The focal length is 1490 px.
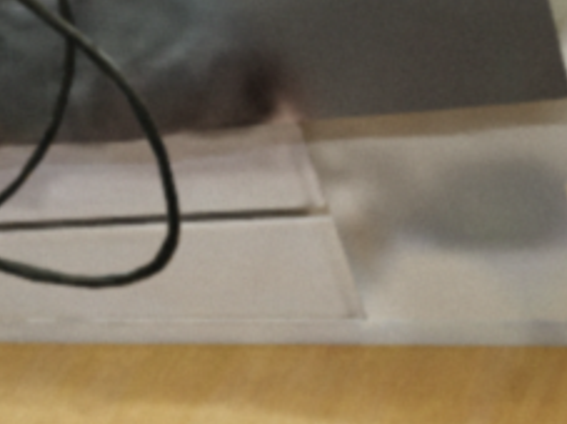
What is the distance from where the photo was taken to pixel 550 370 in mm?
2187

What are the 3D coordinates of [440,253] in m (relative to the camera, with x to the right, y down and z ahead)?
(0.225, 0.059, 2.194)

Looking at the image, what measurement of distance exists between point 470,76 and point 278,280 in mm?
538

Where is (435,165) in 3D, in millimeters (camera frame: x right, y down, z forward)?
(208, -64, 2100)

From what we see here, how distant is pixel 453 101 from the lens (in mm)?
1985

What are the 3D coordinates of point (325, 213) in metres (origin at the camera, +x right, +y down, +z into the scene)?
(0.062, 0.002, 2.242)

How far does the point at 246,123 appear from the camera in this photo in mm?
2125

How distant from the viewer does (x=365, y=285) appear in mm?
2284

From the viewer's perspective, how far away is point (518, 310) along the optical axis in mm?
2211

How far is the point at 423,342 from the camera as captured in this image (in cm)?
231.3

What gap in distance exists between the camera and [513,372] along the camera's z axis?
2.205m

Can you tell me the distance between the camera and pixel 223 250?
7.677ft

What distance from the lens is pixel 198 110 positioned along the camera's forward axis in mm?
2136

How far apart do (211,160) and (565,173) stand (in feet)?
1.703
